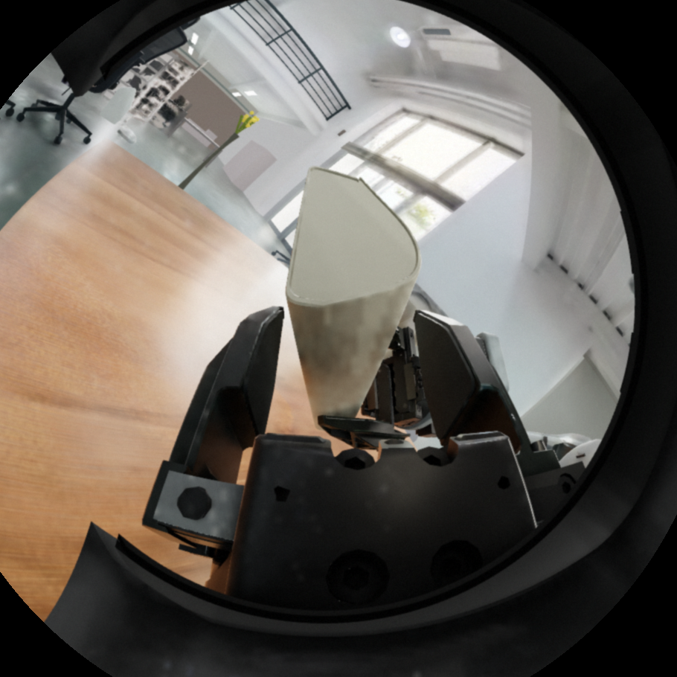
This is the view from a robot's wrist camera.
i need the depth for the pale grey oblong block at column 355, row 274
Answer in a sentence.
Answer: From the viewpoint of this photo, the pale grey oblong block at column 355, row 274 is 6 cm away.
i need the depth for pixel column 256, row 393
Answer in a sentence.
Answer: From the viewpoint of this photo, pixel column 256, row 393 is 7 cm away.
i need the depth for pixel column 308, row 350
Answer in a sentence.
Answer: From the viewpoint of this photo, pixel column 308, row 350 is 8 cm away.
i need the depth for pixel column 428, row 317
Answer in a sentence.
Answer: From the viewpoint of this photo, pixel column 428, row 317 is 10 cm away.
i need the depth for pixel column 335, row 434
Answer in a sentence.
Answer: From the viewpoint of this photo, pixel column 335, row 434 is 16 cm away.
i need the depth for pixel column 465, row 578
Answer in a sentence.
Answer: From the viewpoint of this photo, pixel column 465, row 578 is 1 cm away.
